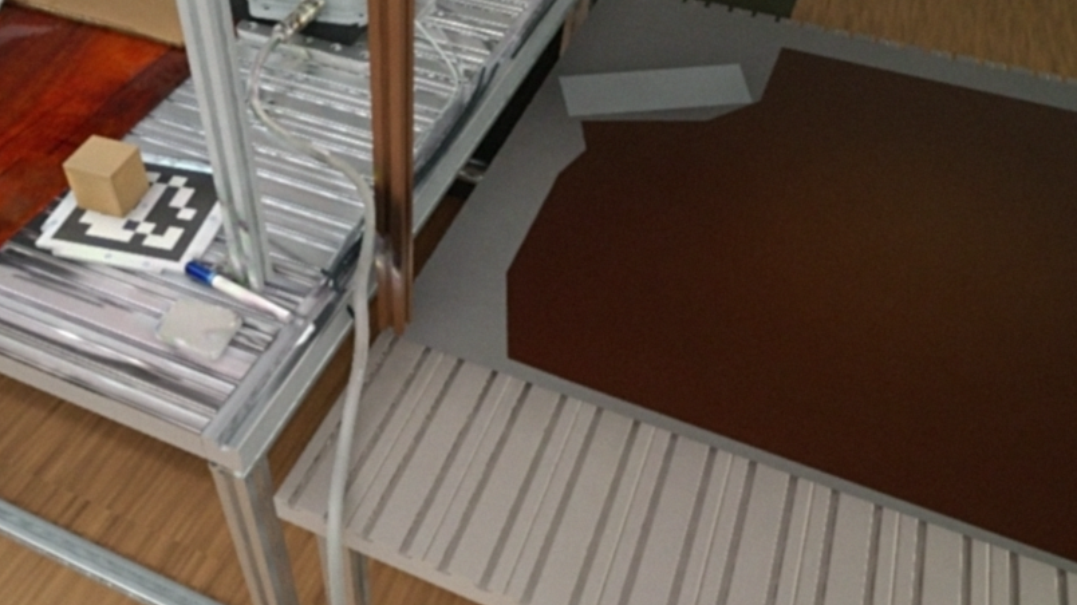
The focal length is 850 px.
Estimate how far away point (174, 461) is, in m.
1.623
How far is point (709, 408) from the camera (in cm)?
90.4
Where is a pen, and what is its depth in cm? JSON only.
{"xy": [281, 313], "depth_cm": 83.8}
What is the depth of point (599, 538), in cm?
81.7
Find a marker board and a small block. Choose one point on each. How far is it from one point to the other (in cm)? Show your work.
Marker board: at (177, 229), depth ≈ 93.1 cm
Small block: at (103, 178), depth ≈ 90.0 cm
Offset across the image ≈ 8.5 cm
Depth offset = 93.1 - 90.0 = 3.1 cm
Distance = √(offset across the image² + depth offset²) = √(8.5² + 3.1²) = 9.0 cm
